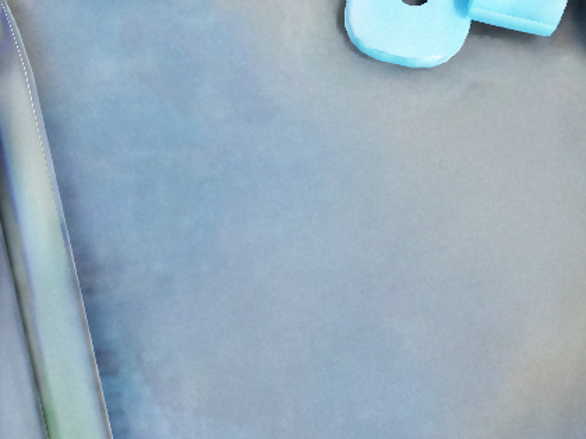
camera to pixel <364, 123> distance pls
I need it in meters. 0.117 m
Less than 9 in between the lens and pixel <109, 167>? Yes
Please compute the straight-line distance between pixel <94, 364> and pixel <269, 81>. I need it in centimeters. 3.3 cm
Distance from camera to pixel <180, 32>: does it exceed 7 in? No
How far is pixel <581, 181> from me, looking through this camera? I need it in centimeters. 11.7 cm
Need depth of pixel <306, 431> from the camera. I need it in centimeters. 11.1 cm
